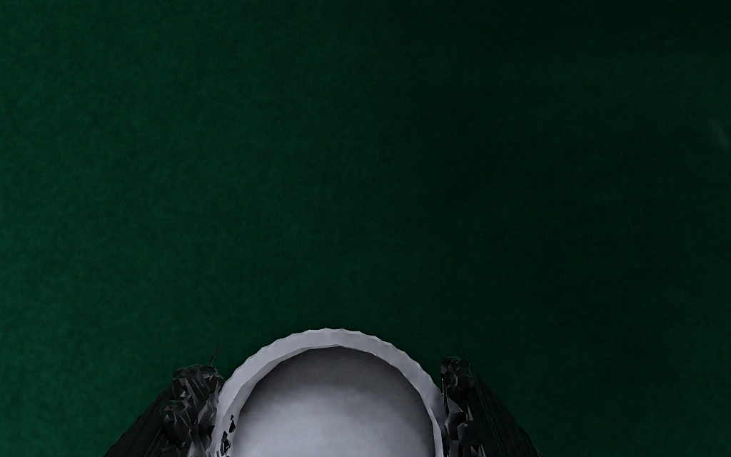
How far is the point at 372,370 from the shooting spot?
4.56 inches

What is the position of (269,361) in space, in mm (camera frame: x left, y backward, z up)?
(12, -103, -16)

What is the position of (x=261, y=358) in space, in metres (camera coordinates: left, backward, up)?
(0.012, -0.103, -0.016)

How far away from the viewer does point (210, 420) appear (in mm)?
99

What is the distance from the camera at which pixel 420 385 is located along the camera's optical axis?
10.2 cm

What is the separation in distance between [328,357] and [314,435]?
0.41 inches

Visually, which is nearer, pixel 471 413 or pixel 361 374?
pixel 471 413

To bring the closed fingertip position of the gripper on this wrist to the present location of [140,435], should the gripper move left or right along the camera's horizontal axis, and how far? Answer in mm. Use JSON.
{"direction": "left", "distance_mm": 18}

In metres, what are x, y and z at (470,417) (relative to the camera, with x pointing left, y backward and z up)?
(-0.011, -0.091, -0.020)

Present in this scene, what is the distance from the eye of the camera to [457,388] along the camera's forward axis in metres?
0.10

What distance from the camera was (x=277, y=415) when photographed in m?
0.12

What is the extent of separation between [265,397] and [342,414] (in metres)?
0.01

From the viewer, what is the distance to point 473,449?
3.36 inches

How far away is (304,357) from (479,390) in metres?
0.03

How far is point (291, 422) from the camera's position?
4.53 inches

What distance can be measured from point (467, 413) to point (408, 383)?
0.078ft

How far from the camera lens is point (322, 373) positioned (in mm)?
116

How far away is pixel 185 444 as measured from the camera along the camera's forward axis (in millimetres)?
88

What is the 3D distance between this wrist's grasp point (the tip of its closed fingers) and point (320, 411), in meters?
0.008

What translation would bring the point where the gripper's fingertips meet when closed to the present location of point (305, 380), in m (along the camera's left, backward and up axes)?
(0.004, -0.008, 0.001)

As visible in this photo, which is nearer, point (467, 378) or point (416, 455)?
point (467, 378)
